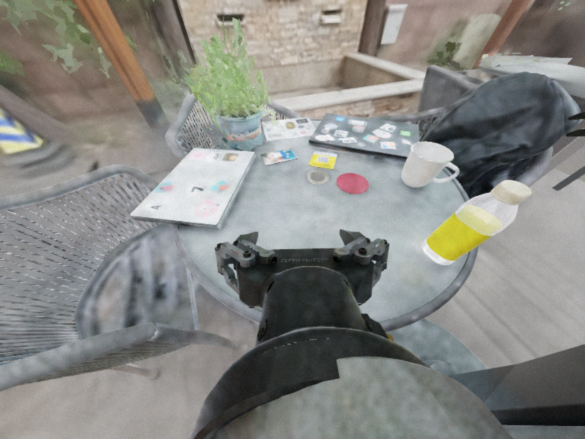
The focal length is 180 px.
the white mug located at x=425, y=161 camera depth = 429 millimetres
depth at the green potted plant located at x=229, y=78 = 467 millimetres
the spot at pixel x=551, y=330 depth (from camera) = 922 millimetres
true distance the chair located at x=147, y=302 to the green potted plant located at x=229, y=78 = 754 millimetres
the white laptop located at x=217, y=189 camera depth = 482 millimetres
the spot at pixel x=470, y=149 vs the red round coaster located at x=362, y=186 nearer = the red round coaster located at x=362, y=186
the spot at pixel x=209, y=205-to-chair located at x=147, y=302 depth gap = 175 millimetres
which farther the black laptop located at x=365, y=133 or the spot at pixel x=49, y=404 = the spot at pixel x=49, y=404
